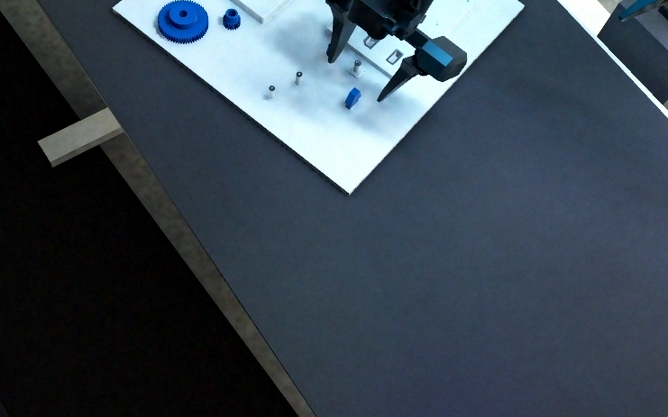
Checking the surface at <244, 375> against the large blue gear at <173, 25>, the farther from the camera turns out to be the surface at <244, 375>.
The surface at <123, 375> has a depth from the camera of 168.2 cm.
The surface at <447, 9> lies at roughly 107.4 cm from the camera.
